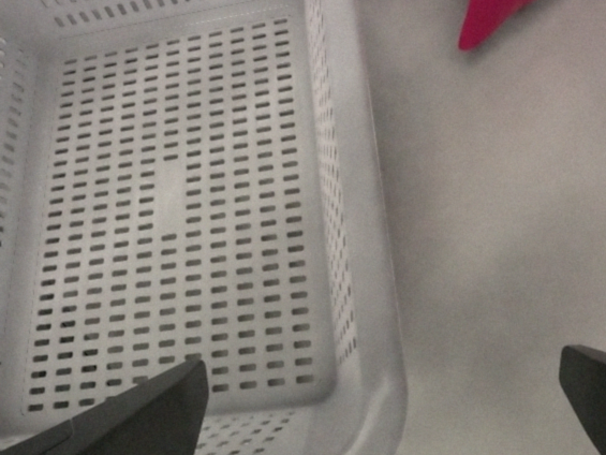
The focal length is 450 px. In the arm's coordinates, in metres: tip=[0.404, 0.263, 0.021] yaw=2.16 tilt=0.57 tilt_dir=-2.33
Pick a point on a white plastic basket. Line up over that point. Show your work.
White plastic basket: at (325, 28)
Where the gripper would land: (389, 378)
Gap right in the picture ≈ -0.017 m
Gap up in the picture ≈ 0.144 m
Picture right, in the arm's axes = (cos(yaw), sin(yaw)) = (cos(2.16), sin(2.16)) = (-0.556, 0.831)
Picture up, in the arm's axes = (-sin(yaw), cos(yaw)) = (-0.831, -0.556)
Move = gap right × picture right + gap up × picture up = -0.017 × (-0.556, 0.831) + 0.144 × (-0.831, -0.556) = (-0.110, -0.094) m
Goal = tip + move = (0.404, 0.263) + (-0.110, -0.094) = (0.294, 0.169) m
Distance to move = √((-0.110)² + (-0.094)²) = 0.145 m
Lined up already (within 0.02 m)? 0.145 ≥ 0.02, so no
